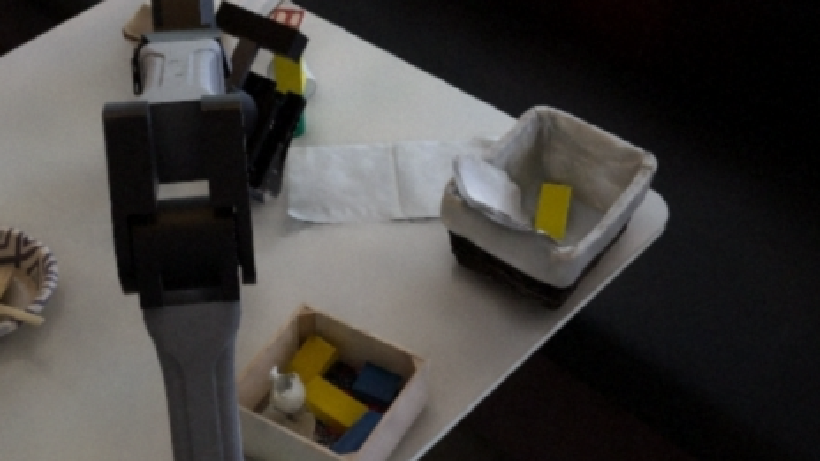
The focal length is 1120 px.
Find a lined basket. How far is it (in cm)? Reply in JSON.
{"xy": [599, 156], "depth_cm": 111.7}
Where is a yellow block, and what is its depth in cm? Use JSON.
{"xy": [304, 364], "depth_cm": 101.1}
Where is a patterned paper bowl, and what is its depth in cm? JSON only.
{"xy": [15, 255], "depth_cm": 112.3}
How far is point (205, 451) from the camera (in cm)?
76.5
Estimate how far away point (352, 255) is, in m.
1.133
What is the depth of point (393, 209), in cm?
117.0
